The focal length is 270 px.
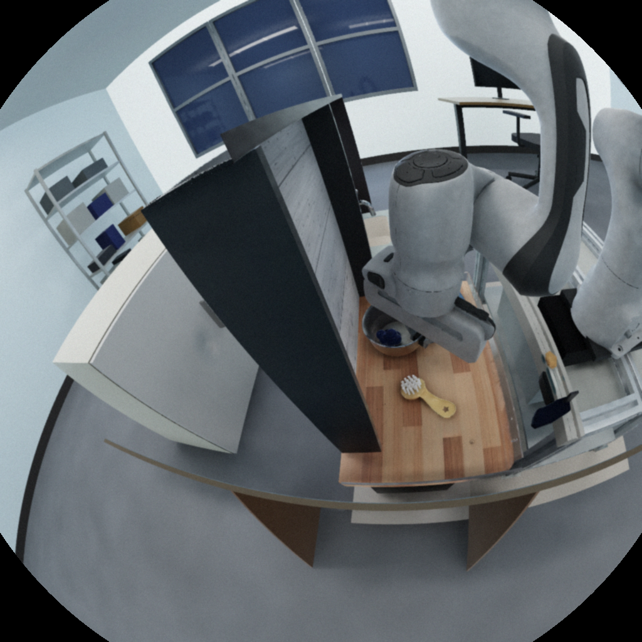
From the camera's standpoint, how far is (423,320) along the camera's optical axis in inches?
13.55

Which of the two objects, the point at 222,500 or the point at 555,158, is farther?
the point at 222,500

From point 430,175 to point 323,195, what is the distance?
0.716ft

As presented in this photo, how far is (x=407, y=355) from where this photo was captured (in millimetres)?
445

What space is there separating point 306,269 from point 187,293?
2.577ft

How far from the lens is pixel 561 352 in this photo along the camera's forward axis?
0.344 metres

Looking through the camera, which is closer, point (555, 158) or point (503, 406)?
point (555, 158)

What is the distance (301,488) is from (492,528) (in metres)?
0.630

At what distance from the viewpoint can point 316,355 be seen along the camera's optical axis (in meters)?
0.177

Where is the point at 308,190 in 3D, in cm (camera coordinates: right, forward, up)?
(-1.6, 30.0, 16.0)

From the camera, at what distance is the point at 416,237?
222 millimetres

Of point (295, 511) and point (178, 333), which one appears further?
point (178, 333)

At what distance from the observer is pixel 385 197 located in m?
1.985

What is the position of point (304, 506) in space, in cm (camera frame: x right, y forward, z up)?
(-4.7, 62.0, -52.2)

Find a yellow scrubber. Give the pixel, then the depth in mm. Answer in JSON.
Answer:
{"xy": [414, 390], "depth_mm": 380}

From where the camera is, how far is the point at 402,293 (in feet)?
0.980

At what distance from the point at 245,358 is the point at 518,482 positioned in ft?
3.688

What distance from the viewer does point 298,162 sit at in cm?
27.6
